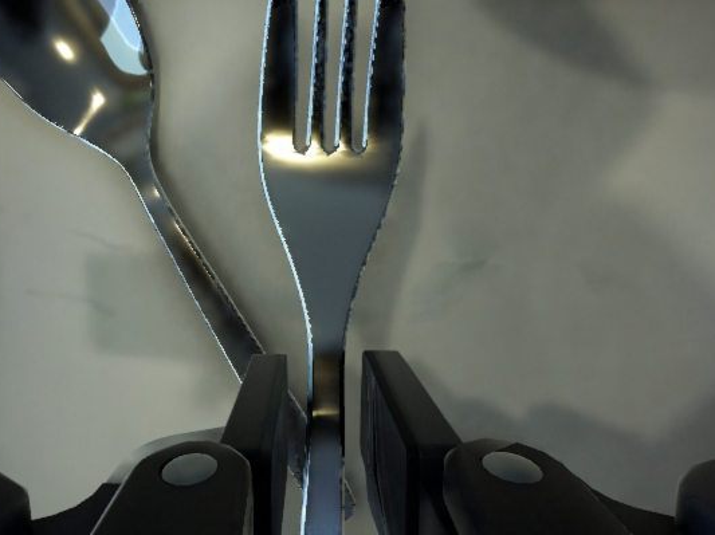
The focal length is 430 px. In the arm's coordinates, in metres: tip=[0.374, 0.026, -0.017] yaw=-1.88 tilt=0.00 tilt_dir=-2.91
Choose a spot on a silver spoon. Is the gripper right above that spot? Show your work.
Silver spoon: at (59, 54)
Where the gripper would land: (316, 339)
Gap right in the image ~ -0.069 m
Gap up in the image ~ 0.080 m
Image right, in the arm's axes = (cos(yaw), sin(yaw)) = (cos(-1.88), sin(-1.88)) = (-0.304, -0.953)
Image up, in the arm's axes = (-sin(yaw), cos(yaw)) = (0.953, -0.304)
Move = gap right * image right + gap up * image up = -0.069 * (-0.304, -0.953) + 0.080 * (0.953, -0.304) = (0.097, 0.041) m
Target = tip + move = (0.374, 0.026) + (0.097, 0.041) = (0.471, 0.067) m
Length of the move = sqrt(0.097**2 + 0.041**2) = 0.105 m
Lined up (within 0.02 m)? 0.105 >= 0.02, so no
